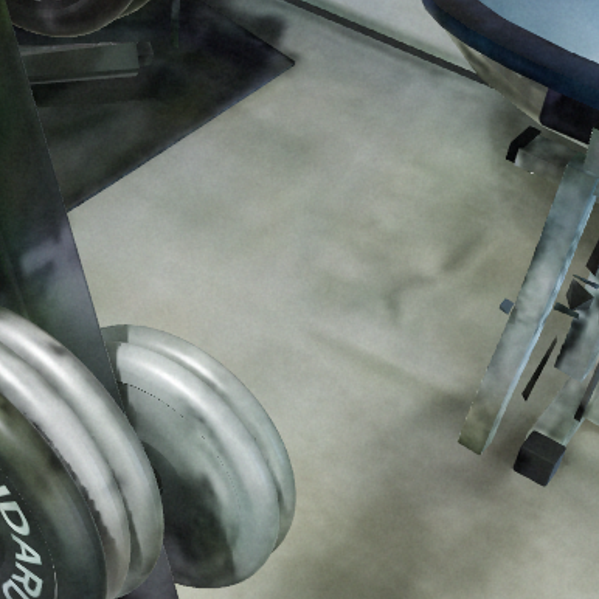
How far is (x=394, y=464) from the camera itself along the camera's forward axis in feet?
5.673

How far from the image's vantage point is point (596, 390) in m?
1.775

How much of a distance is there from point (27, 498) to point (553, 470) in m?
1.347

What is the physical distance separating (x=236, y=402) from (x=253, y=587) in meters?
0.996

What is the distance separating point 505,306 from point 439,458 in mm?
417

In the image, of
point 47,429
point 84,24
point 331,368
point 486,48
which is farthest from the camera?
point 331,368

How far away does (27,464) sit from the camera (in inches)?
18.35

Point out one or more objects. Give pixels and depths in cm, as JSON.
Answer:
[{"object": "round weight", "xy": [53, 497], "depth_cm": 46.9}]

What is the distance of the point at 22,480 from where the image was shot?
469 millimetres

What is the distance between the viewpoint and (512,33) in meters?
1.291

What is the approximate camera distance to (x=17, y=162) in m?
0.505

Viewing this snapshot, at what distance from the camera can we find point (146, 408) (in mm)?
587

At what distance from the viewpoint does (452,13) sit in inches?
52.43

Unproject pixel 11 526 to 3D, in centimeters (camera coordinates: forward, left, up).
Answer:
(49.8, 12.0, -9.5)

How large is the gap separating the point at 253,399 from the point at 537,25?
0.830 meters

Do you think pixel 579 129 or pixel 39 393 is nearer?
pixel 39 393

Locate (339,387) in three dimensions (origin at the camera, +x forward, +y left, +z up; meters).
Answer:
(1.842, -0.061, -0.135)

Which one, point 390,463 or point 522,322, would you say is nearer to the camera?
point 522,322
